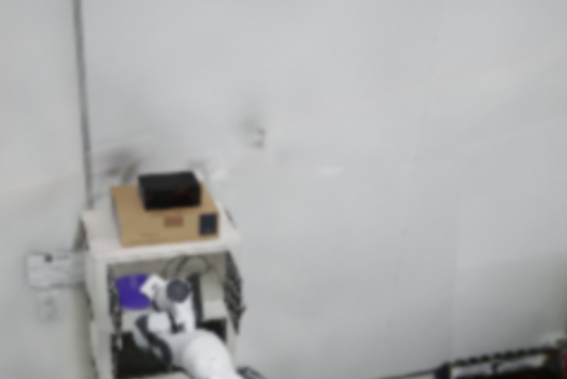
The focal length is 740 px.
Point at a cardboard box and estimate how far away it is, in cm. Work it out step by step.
Pixel: (129, 220)
Opposite edges: (112, 218), (218, 208)
Apparent size = sqrt((218 - 112)^2 + (218 - 208)^2) = 106 px
True size: about 33.0 cm
Depth = focal length * true size / apparent size = 740 * 33.0 / 106 = 230.4 cm
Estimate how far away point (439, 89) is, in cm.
275.4
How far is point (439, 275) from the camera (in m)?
3.21
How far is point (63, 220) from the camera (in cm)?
249.4
